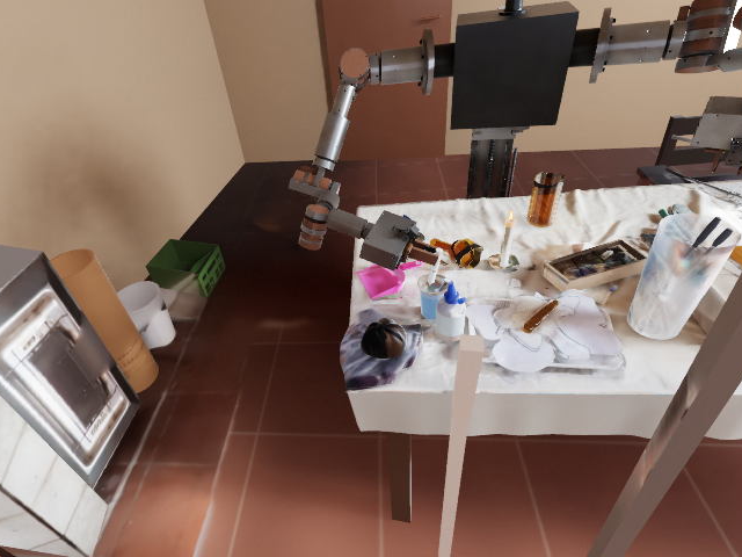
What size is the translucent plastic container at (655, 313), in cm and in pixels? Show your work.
True size ≈ 26.0 cm
Edge pixels: (635, 331), (709, 216)
Apparent size = √((709 − 635)² + (331 − 216)²) = 137 px
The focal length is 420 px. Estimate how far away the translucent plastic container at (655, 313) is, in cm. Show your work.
Distance = focal length × true size / apparent size = 420 × 26.0 / 137 = 79.7 cm
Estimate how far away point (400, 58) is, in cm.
121.1
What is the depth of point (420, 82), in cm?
128.0
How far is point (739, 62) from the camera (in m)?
0.926
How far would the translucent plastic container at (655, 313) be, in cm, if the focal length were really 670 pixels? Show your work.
Distance = focal length × true size / apparent size = 670 × 26.0 / 137 = 127.2 cm
